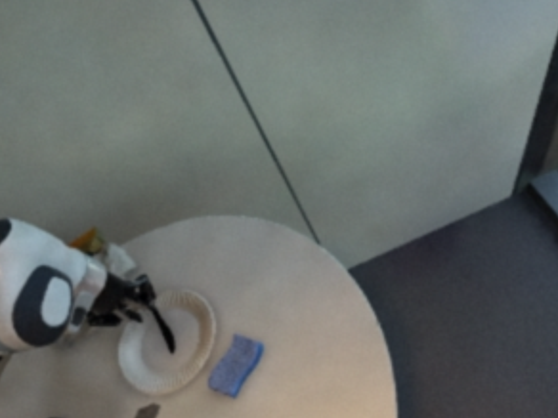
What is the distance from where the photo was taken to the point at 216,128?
3.833ft

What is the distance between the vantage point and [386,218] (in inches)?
68.37

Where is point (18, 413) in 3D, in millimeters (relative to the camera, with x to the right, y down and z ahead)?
(-554, 455, 885)

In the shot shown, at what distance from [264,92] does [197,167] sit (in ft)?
1.008

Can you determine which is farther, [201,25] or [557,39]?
[557,39]

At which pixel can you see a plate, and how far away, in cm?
[174, 306], 89.7 cm

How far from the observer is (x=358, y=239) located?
1802 mm

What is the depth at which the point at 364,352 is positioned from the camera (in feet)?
2.270

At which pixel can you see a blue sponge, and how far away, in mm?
[237,373], 736 mm

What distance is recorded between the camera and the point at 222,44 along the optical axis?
1.005 meters

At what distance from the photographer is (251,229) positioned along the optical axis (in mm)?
954

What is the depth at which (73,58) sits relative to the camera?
0.954 m

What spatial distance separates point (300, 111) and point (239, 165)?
255 millimetres

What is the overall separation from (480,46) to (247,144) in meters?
0.768

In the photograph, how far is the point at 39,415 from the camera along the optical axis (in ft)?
2.834

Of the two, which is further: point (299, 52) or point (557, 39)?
point (557, 39)

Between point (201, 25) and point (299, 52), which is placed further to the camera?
point (299, 52)

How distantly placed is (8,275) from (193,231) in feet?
1.580

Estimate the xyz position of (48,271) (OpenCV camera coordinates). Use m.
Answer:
(-0.309, 0.095, 0.585)
